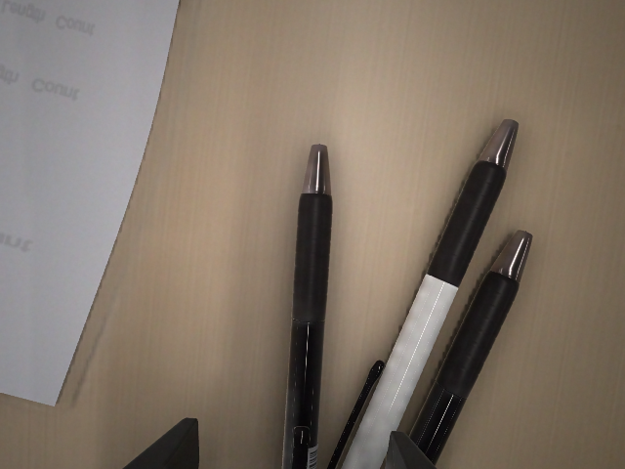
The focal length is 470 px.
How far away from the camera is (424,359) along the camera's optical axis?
0.140m

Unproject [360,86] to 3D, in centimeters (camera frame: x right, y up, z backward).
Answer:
(1.6, 4.8, -15.0)

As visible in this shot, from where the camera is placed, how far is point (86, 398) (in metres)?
0.149

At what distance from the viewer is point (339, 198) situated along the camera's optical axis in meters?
0.150

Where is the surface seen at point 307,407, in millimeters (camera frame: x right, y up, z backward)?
(-2, -52, -139)

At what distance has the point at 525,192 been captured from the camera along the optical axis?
5.93 inches

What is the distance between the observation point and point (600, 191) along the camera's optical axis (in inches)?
5.94

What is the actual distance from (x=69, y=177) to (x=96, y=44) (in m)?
0.043

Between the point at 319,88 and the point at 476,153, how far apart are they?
0.180ft

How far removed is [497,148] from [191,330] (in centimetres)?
11.1

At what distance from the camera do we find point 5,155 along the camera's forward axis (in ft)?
0.485

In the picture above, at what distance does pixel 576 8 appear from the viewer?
15.1 centimetres

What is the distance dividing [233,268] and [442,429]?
8.1cm

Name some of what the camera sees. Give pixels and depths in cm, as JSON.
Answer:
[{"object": "black writing utensil", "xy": [317, 255], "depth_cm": 13.9}, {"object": "white writing utensil", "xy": [405, 357], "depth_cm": 14.0}]

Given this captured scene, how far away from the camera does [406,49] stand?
150mm
